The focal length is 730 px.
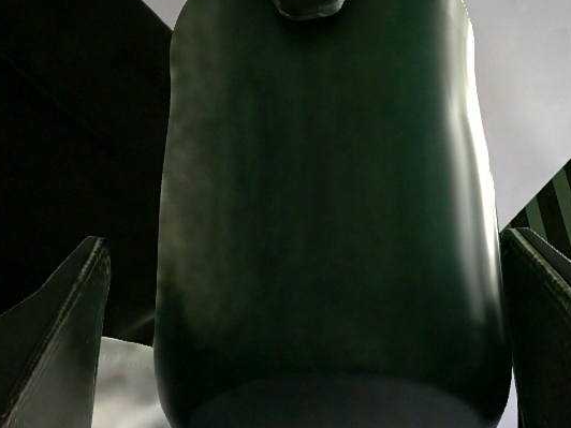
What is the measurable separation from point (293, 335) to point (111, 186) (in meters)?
0.46

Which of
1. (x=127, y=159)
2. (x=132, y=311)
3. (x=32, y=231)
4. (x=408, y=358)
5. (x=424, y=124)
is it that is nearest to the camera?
(x=408, y=358)

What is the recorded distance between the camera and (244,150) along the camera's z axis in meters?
0.14

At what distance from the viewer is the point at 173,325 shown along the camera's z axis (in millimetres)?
132

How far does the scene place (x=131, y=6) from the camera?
0.48m

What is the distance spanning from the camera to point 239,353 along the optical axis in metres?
0.12

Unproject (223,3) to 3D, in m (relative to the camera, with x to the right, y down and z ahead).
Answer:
(-0.015, -0.051, 0.175)

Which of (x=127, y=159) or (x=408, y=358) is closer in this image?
(x=408, y=358)

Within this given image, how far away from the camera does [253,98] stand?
14.8 centimetres

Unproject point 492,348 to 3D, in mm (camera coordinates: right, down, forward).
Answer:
(36, 23, 128)

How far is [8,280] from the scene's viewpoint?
0.60 m

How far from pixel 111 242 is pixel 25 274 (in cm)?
7.6

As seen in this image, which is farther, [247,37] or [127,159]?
[127,159]

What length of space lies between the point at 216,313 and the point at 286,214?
21 millimetres

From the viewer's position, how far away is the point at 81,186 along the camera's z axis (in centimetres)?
55.5

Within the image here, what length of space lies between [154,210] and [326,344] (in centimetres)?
46.9

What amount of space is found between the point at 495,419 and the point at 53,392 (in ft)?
0.26

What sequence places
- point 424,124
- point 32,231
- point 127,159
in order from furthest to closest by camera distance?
point 32,231
point 127,159
point 424,124

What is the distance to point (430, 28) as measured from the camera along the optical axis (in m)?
0.17

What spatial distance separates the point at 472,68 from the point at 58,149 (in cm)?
40.7

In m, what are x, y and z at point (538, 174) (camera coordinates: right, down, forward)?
(0.363, -0.057, 1.060)

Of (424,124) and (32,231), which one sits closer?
(424,124)

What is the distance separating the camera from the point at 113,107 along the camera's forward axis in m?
0.51
